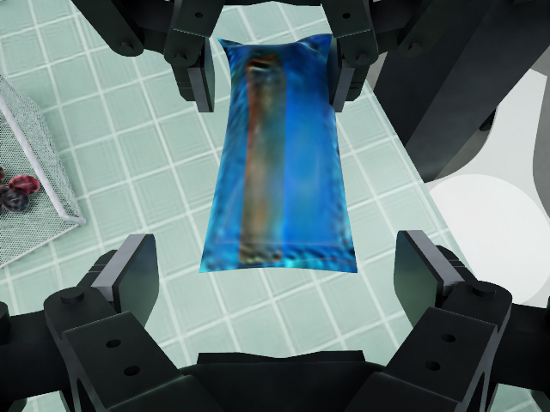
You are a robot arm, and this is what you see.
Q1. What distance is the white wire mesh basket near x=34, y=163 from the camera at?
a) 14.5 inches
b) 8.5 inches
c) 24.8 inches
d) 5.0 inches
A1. a)

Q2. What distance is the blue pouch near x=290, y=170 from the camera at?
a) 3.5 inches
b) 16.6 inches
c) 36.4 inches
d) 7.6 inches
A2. d)

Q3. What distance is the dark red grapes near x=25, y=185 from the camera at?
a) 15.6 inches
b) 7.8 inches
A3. a)

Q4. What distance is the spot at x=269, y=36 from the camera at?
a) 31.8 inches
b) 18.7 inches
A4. b)

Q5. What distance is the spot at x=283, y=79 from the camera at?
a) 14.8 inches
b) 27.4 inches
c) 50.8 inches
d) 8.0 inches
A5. d)

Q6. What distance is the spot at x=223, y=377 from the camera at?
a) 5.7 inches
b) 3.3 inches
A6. b)

